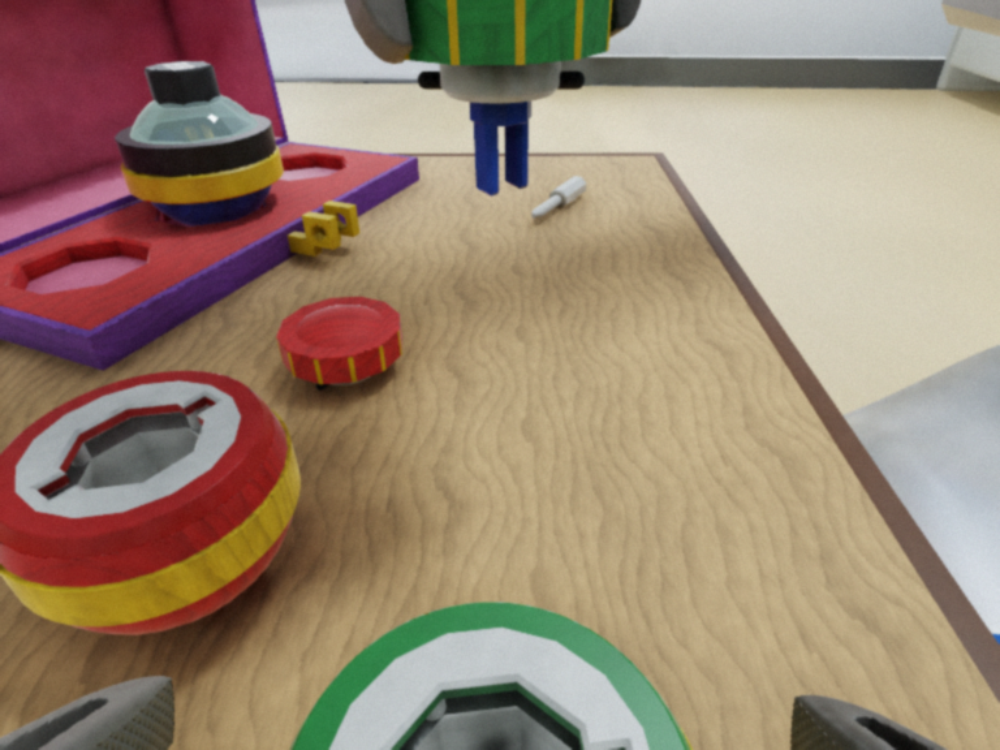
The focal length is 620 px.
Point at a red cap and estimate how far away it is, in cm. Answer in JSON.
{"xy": [326, 327], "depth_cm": 22.6}
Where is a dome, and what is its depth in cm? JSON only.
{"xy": [185, 139], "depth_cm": 30.3}
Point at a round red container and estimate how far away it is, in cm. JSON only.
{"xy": [199, 504], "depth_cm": 12.5}
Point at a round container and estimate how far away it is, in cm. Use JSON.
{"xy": [190, 199], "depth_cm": 30.9}
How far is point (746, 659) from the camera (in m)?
0.14
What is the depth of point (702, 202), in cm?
122.8
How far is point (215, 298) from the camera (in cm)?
29.0
